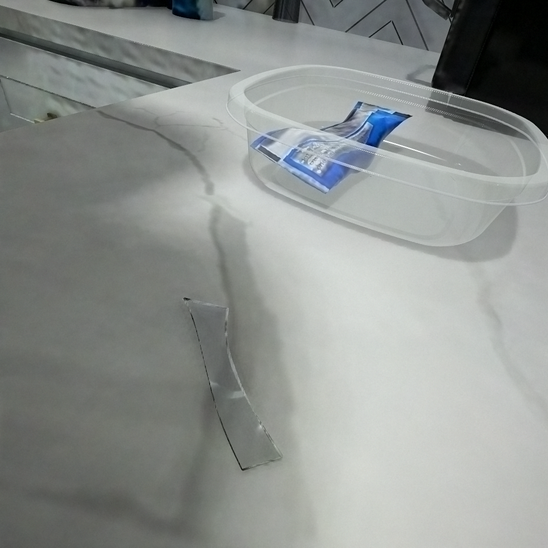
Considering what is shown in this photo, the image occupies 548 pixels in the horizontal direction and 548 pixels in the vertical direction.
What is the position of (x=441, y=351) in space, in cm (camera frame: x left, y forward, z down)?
(-6.1, 13.0, 2.8)

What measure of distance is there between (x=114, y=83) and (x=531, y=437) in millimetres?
621

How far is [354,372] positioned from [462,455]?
0.121 ft

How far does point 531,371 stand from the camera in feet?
0.42

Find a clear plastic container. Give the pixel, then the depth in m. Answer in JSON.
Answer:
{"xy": [396, 183], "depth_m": 0.155}

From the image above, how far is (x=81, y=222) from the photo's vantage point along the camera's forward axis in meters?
0.16

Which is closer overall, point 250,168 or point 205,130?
point 250,168

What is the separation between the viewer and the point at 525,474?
99mm

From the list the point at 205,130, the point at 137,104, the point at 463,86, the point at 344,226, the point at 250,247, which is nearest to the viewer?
the point at 250,247

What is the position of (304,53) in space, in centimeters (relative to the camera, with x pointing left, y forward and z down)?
(-4.9, 57.3, -35.6)

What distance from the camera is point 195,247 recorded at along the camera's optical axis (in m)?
0.15

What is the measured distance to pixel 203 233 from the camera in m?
0.16

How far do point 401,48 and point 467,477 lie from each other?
941mm

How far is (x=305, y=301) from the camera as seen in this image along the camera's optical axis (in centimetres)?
14.0

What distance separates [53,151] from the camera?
204 mm

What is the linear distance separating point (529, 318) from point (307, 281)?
0.313 ft

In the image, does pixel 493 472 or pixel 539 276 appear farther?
pixel 539 276

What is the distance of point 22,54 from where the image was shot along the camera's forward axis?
0.57 metres
